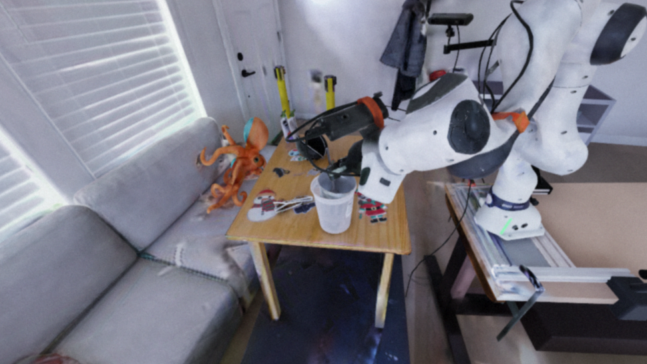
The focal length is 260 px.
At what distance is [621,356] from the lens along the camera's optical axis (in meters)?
1.192

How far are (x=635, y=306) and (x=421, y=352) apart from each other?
849 millimetres

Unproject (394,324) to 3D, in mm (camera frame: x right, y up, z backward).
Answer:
(281, -565, -1007)

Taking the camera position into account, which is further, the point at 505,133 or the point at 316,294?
the point at 316,294

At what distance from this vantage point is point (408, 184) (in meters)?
2.322

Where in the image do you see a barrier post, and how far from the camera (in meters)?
(330,101), 1.836 meters

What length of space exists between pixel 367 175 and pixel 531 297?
2.450ft

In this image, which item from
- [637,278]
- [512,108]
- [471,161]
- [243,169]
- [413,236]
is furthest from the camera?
[413,236]

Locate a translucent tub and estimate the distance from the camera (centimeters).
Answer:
(328, 216), 65.1 centimeters

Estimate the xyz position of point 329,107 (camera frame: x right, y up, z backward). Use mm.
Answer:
(45, 537, -1860)

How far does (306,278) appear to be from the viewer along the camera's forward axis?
3.915 feet

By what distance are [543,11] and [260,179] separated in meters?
0.817

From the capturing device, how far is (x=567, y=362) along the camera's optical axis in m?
1.190

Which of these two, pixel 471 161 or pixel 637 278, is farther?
pixel 637 278

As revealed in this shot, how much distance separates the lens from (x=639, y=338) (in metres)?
1.033

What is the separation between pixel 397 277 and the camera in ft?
3.820

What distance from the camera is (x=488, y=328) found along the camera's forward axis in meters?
1.329

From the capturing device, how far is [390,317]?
1028 millimetres

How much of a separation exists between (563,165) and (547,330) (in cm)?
87.5
